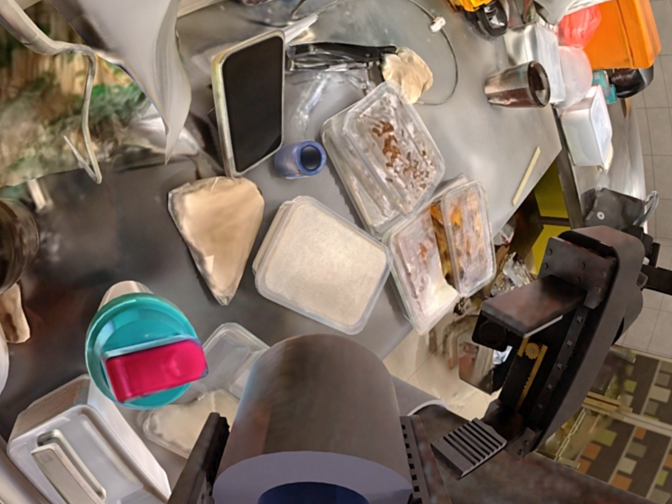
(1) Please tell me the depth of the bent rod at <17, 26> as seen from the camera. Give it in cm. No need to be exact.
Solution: 4 cm
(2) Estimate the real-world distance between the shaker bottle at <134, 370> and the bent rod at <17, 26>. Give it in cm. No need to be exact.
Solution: 24 cm
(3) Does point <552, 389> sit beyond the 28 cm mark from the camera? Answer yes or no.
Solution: no
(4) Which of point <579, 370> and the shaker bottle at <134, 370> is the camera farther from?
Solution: the shaker bottle at <134, 370>
